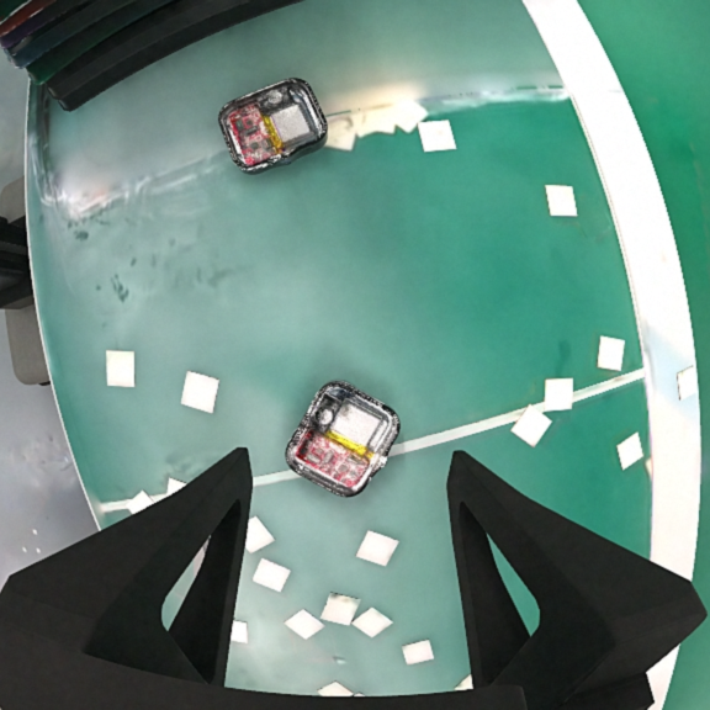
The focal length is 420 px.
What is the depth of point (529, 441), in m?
0.183
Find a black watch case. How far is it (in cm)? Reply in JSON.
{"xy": [343, 424], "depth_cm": 17.6}
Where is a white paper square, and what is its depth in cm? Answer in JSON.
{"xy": [366, 620], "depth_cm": 18.7}
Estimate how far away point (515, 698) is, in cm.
3.3
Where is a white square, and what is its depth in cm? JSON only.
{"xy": [560, 388], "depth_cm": 18.2}
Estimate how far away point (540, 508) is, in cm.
7.4
